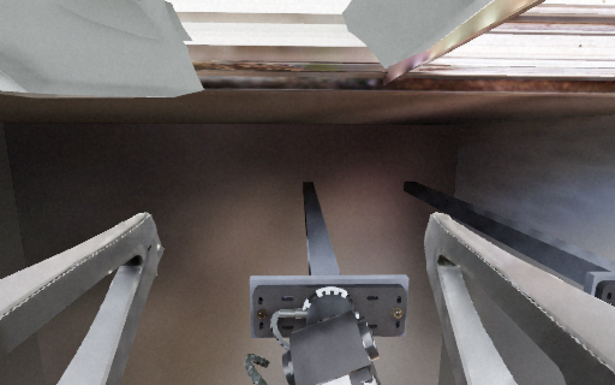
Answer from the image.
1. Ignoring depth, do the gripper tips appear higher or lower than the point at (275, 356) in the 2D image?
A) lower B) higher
B
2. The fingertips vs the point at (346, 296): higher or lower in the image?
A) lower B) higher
B
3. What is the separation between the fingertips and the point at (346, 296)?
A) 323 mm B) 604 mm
A
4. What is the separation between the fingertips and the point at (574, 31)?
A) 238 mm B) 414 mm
B
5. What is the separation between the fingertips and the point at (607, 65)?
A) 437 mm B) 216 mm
A
